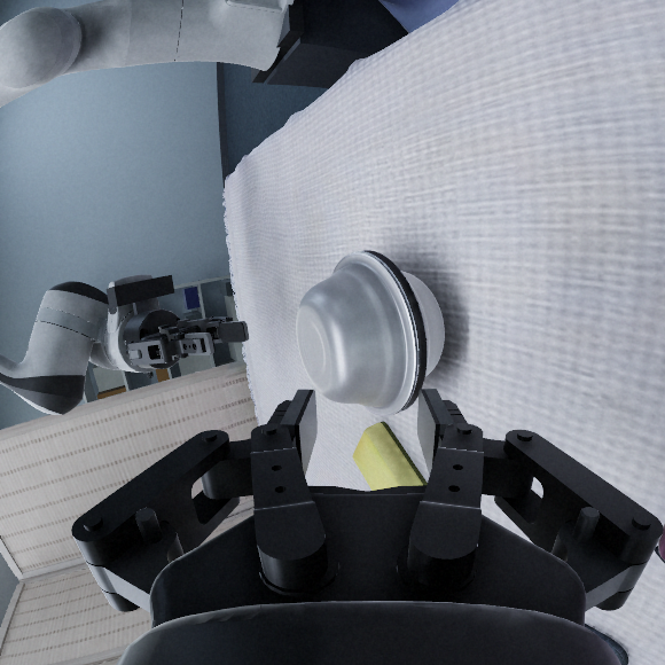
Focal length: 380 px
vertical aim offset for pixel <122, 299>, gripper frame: Up by 1 in.
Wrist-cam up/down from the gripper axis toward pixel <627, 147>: Up.
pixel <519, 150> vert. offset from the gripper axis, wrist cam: Up by 5 in.
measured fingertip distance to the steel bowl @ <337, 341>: 4 in.
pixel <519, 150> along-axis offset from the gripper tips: 3 in.
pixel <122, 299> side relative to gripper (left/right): Left.
